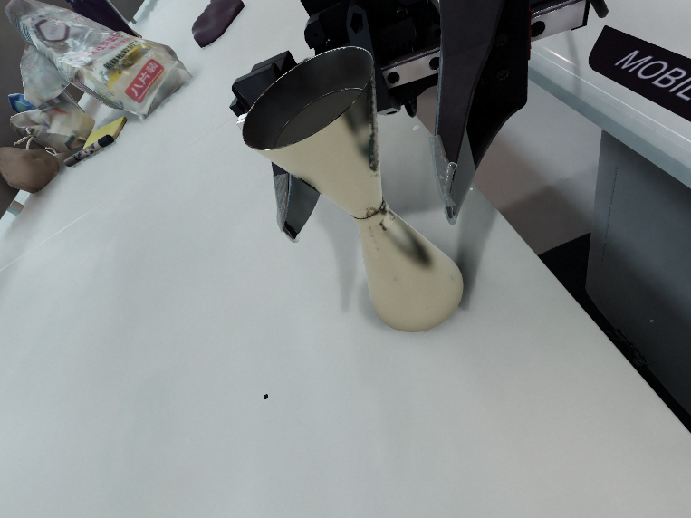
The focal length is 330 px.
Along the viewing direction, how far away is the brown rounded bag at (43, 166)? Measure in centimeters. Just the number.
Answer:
64.4
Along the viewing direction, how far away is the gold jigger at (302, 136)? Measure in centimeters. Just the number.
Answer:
10.6
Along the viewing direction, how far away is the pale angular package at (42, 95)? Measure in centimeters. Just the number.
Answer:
58.6
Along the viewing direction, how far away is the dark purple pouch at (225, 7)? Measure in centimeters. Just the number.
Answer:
72.3
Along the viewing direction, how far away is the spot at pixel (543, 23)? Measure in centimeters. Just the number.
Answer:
13.2
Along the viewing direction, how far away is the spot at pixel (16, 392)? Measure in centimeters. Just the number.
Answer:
30.2
